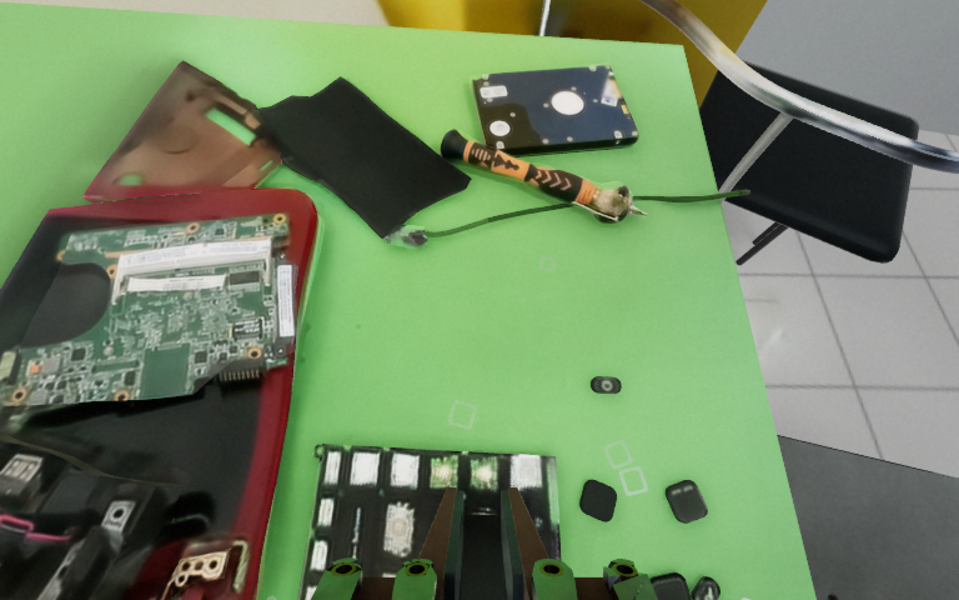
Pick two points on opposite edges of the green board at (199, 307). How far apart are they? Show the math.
Real size: about 12.5 cm
Opposite edges: (33, 316), (294, 302)
Size in pixels = sqrt((294 - 33)^2 + (316 - 302)^2) = 261 px
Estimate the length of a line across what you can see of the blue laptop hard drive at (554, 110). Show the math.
Real size: about 10.5 cm
Opposite edges: (477, 118), (626, 104)
Size in pixels = sqrt((626 - 477)^2 + (118 - 104)^2) = 150 px
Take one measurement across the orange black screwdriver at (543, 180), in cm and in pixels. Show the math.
Real size: about 13.2 cm
Opposite edges: (439, 147), (646, 214)
Size in pixels = sqrt((646 - 439)^2 + (214 - 147)^2) = 218 px
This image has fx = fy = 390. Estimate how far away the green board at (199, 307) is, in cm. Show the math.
Depth = focal length * real size / size in pixels = 390 * 12.5 / 261 = 18.7 cm
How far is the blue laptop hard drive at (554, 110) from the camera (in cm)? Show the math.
Depth = focal length * real size / size in pixels = 390 * 10.5 / 150 = 27.3 cm
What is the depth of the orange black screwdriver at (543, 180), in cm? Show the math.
Depth = focal length * real size / size in pixels = 390 * 13.2 / 218 = 23.6 cm
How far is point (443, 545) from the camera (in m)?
0.119
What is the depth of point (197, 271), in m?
0.200
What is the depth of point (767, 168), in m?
0.726
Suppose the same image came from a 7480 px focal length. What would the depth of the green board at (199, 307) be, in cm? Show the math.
Depth = focal length * real size / size in pixels = 7480 * 12.5 / 261 = 358.2 cm
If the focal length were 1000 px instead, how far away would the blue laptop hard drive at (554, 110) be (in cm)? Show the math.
Depth = focal length * real size / size in pixels = 1000 * 10.5 / 150 = 70.0 cm
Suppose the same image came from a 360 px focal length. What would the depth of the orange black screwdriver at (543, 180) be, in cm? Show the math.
Depth = focal length * real size / size in pixels = 360 * 13.2 / 218 = 21.8 cm
